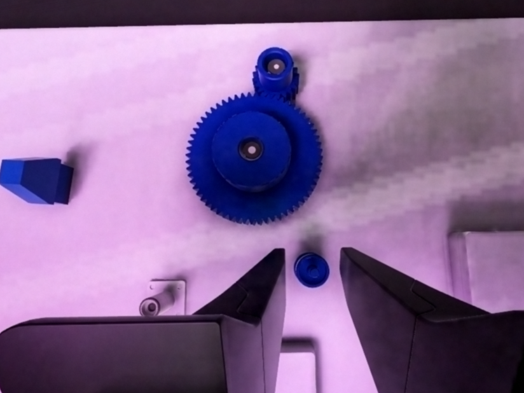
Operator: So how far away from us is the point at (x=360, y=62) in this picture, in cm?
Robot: 14.1 centimetres
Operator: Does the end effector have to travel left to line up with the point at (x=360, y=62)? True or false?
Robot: false
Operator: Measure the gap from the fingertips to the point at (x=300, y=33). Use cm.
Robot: 11.8 centimetres
